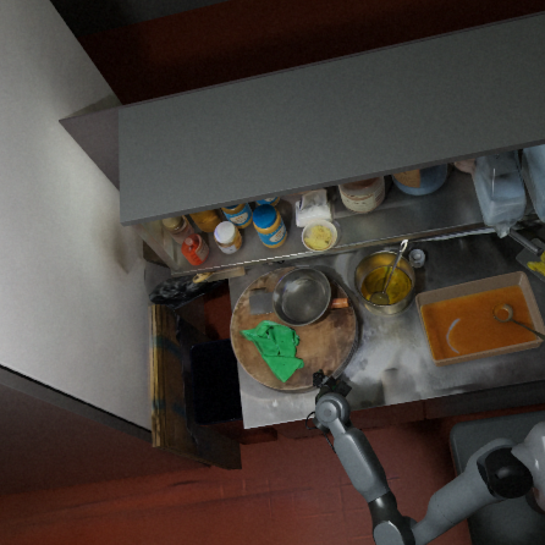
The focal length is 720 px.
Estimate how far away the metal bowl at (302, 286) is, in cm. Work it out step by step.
Real span ≈ 20.7 cm
Edge pixels: (279, 318), (323, 274)
Apparent span = √((323 − 279)² + (318 − 274)²) = 62 px
Distance = focal length × real span ÷ apparent span = 720 × 20.7 ÷ 62 = 240.4 cm
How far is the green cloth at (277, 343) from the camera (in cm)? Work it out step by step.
Real span ≈ 20.7 cm
Edge pixels: (259, 322), (298, 368)
Apparent span = √((298 − 259)² + (368 − 322)²) = 60 px
Distance = focal length × real span ÷ apparent span = 720 × 20.7 ÷ 60 = 248.4 cm
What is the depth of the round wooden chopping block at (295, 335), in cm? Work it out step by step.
Real span ≈ 43.4 cm
Edge pixels: (240, 297), (344, 369)
Apparent span = √((344 − 240)² + (369 − 297)²) = 126 px
Distance = focal length × real span ÷ apparent span = 720 × 43.4 ÷ 126 = 248.0 cm
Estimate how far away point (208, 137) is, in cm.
202.2
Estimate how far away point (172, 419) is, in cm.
249.5
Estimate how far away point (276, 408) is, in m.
2.383
